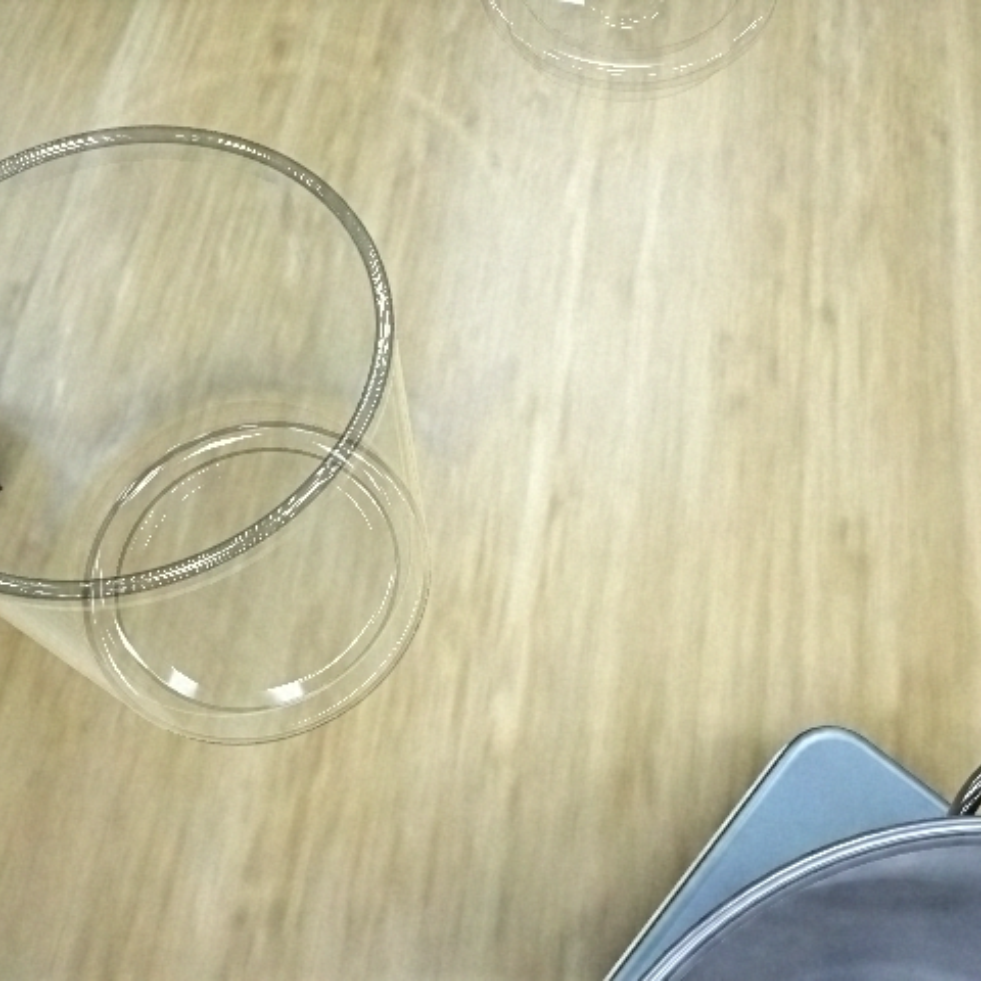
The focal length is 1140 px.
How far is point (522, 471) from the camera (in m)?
0.28
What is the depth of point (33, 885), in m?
0.24
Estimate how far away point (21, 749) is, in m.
0.25
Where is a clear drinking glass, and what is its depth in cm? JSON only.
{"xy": [219, 342], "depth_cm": 25.1}
